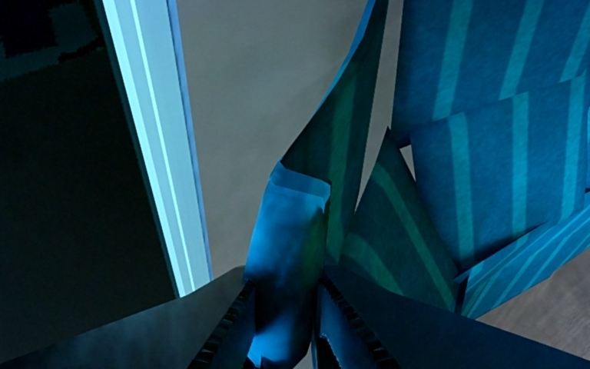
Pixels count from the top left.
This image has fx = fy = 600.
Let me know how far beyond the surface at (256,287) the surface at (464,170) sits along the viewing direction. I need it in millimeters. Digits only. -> 114
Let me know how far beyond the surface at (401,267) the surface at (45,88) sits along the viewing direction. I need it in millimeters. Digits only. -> 273
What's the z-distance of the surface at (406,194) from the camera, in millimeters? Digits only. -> 199
